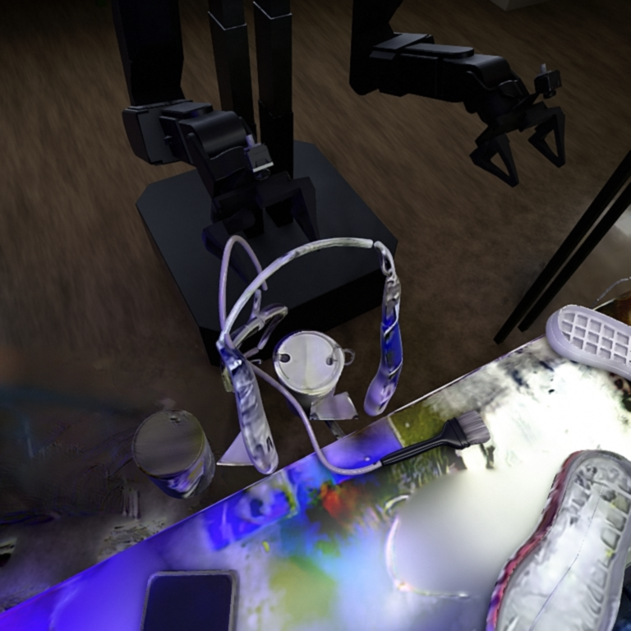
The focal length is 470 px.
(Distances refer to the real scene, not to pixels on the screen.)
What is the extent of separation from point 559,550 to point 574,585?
0.030 metres

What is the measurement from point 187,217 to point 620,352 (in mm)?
1120

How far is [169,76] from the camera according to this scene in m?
0.780

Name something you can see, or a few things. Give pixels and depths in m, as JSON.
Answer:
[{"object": "black brush", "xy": [475, 428], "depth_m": 0.514}, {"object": "white shoe sole", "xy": [595, 337], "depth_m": 0.587}, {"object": "hose", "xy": [323, 244], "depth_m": 0.379}]

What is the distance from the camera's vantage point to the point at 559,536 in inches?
17.96

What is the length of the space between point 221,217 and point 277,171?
0.619 meters

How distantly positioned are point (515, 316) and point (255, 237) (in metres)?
0.771

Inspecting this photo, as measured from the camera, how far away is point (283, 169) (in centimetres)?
117.6

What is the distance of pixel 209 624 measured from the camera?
16.10 inches

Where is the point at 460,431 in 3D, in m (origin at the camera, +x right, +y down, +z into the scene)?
(0.159, 0.128, 0.512)

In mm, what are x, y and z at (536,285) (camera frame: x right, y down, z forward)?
(573, -78, 1206)

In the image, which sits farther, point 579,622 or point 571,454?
point 571,454

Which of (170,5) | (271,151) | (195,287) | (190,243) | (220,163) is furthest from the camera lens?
(190,243)

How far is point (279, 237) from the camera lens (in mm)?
1317

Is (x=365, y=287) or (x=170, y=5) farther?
(x=365, y=287)

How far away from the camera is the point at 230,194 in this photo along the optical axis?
0.550 metres

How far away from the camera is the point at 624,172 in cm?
89.1

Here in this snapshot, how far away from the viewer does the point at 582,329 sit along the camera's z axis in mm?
587
